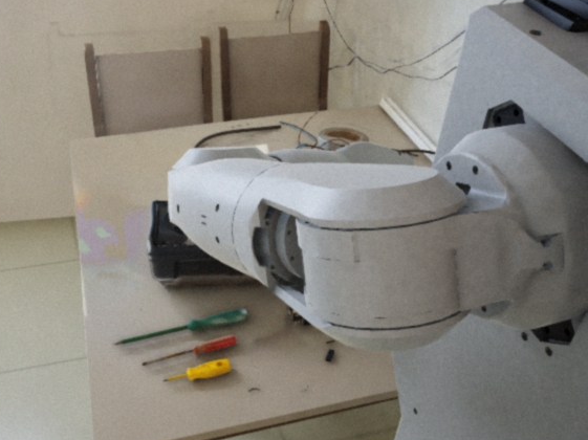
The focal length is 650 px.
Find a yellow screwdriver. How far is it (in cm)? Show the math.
Pixel: (191, 373)
Edges: (163, 381), (230, 364)
Size in pixels = sqrt((230 - 163)**2 + (381 - 364)**2) = 69 px
Physical size ~ 11.4 cm
Depth = focal length * physical size / size in pixels = 650 * 11.4 / 69 = 107.4 cm
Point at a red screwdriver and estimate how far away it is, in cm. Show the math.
Pixel: (214, 343)
Edges: (141, 364), (236, 338)
Size in pixels = sqrt((236 - 141)**2 + (364 - 338)**2) = 98 px
Physical size ~ 16.8 cm
Depth = focal length * physical size / size in pixels = 650 * 16.8 / 98 = 111.4 cm
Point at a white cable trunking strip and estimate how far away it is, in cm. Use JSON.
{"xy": [414, 137], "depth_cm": 166.1}
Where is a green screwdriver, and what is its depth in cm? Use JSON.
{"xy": [237, 317], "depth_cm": 118.0}
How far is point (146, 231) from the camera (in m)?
1.378
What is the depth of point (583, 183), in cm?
43.4
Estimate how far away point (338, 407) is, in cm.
107.1
